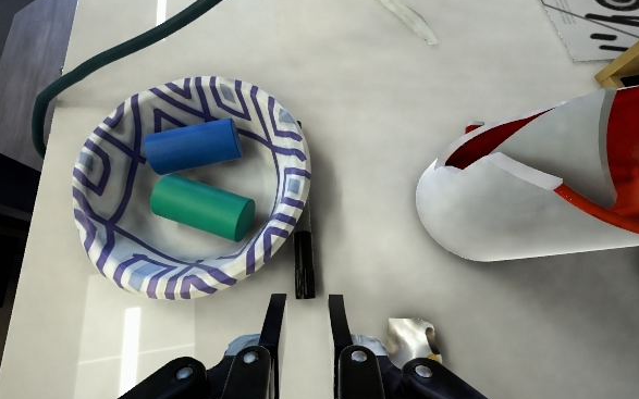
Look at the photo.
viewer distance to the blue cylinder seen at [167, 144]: 17.9 cm
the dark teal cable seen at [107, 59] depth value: 19.7 cm
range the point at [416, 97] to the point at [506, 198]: 15.1 cm
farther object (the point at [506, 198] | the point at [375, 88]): The point at [375, 88]
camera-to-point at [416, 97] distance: 23.6 cm
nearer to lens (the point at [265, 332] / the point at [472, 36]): The point at [265, 332]
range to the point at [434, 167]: 17.3 cm
